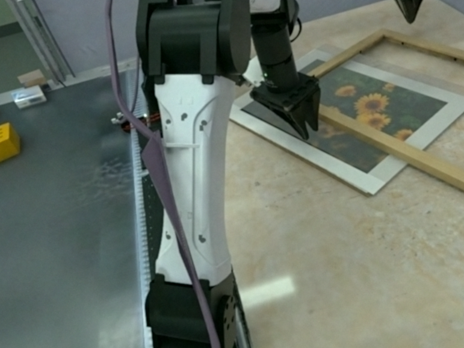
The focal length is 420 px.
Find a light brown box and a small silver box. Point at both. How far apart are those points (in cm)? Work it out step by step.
Light brown box: at (39, 79), depth ≈ 105.6 cm
Small silver box: at (33, 99), depth ≈ 102.4 cm
Difference in the image plane ≈ 5.7 cm
Depth difference = 105.6 - 102.4 = 3.2 cm
Straight-line distance = √(difference in the image plane² + depth difference²) = √(5.7² + 3.2²) = 6.5 cm
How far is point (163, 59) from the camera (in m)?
0.38
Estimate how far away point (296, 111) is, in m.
0.69
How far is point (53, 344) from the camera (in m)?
0.56
